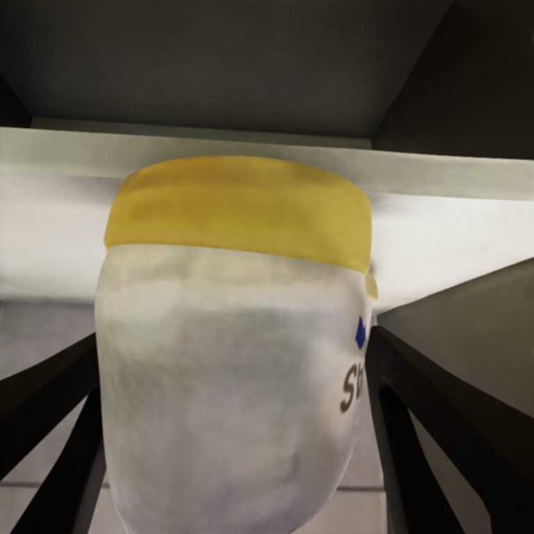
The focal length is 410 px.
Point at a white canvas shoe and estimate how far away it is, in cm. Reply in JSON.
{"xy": [190, 329], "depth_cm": 7.2}
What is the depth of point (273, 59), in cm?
34.6
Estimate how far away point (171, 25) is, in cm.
31.4
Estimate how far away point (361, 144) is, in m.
0.456
